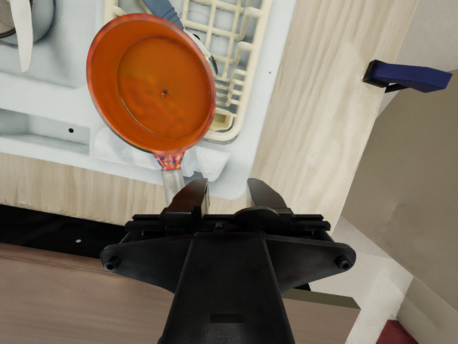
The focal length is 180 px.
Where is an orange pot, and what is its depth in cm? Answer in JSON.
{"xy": [173, 104], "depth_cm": 15.7}
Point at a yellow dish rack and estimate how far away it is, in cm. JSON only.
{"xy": [220, 122], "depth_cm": 20.4}
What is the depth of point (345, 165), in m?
0.273
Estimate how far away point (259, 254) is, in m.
0.060
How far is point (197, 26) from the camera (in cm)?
19.4
